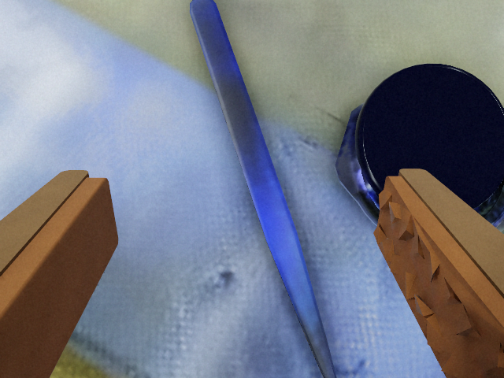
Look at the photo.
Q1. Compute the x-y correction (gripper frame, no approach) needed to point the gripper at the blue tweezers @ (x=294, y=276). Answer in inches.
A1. Right: 0.5 inches, down: 1.6 inches

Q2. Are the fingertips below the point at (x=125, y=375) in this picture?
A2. No

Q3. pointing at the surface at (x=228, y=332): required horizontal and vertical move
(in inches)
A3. Left: 0.2 inches, down: 2.4 inches

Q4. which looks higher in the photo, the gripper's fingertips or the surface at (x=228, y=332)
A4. The gripper's fingertips

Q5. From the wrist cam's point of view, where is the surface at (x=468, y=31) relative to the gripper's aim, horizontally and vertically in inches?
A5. Right: 3.0 inches, up: 0.8 inches

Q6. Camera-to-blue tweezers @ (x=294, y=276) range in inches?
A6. 4.5 inches

